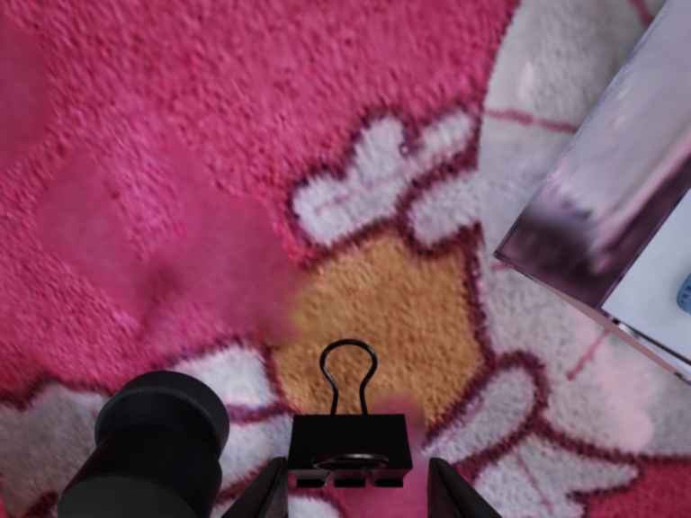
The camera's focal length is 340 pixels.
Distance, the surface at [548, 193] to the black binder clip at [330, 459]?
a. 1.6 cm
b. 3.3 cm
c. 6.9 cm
c
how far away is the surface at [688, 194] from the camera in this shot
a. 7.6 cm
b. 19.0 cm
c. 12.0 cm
a
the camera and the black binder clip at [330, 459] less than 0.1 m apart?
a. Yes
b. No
a
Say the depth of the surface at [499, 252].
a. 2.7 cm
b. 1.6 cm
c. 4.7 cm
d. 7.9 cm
d
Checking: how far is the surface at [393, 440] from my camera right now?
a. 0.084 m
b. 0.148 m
a
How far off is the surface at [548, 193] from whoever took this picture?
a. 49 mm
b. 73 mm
b
